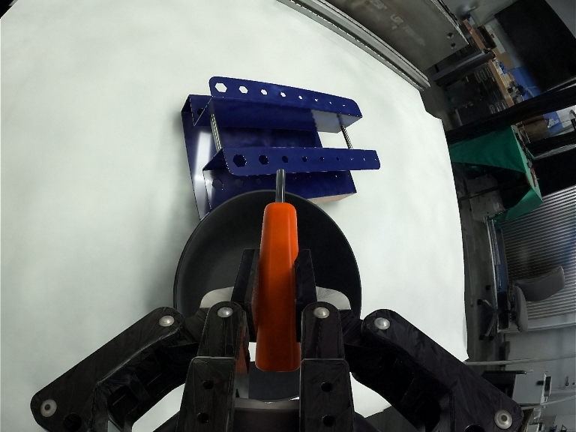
Measured point to point, the blue metal tool holder at column 228, row 124 and point column 223, row 87 are 9 cm apart.
The picture puts the blue metal tool holder at column 228, row 124 at a depth of 27 cm.
The distance from point column 200, row 84 to point column 161, row 400 is 33 cm.
Along the camera's viewing axis, point column 161, row 400 is 18 cm out.
In camera coordinates, point column 200, row 84 has a depth of 30 cm.
From point column 71, row 223 to point column 394, row 286 it is 41 cm.
In this image, the depth of point column 71, row 223 is roughly 20 cm.
